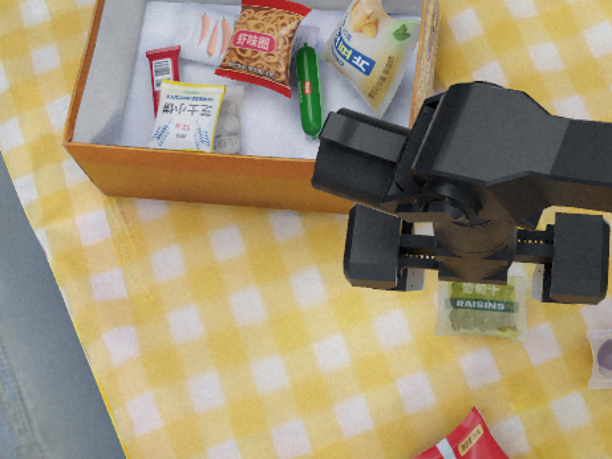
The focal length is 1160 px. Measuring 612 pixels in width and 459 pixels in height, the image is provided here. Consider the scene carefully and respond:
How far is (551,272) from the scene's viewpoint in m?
0.82

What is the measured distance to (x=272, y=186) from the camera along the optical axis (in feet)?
3.19

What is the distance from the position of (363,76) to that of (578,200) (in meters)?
0.41

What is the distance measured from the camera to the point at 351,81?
3.338 ft

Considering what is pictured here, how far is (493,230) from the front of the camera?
71.7 cm

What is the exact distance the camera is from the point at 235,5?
1103 mm

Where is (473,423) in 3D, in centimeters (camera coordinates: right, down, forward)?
(12.9, 15.0, 88.7)

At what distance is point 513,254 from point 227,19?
0.42 m

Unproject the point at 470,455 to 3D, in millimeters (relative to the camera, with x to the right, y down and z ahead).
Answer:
(126, 173, 881)

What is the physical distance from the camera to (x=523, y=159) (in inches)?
24.51

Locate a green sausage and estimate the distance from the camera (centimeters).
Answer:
(317, 118), 102.4 centimeters

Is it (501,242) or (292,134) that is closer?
(501,242)

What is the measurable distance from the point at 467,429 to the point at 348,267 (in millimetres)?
171

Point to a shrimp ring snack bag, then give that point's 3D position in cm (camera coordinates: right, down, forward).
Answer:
[268,49], at (-3.2, -15.7, 101.4)

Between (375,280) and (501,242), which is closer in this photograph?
(501,242)

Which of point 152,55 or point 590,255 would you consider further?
point 152,55

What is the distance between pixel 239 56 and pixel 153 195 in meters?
0.14

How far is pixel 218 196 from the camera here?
1.01 meters

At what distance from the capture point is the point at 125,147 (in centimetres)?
94.2
